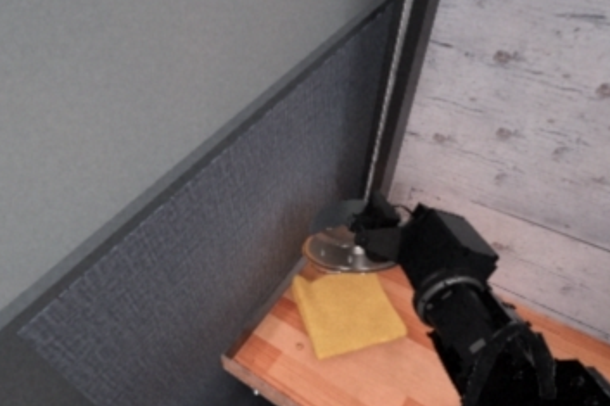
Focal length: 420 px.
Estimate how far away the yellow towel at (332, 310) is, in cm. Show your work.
Actual span ~ 10.7 cm
Edges: (302, 319), (387, 295)
Span in the image = sqrt((387 - 302)**2 + (319 - 295)**2) = 88 px
Depth = focal length * actual span / span in the image = 420 * 10.7 / 88 = 51.1 cm
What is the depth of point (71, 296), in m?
0.241
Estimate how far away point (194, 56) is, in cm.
25.5
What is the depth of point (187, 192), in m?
0.289
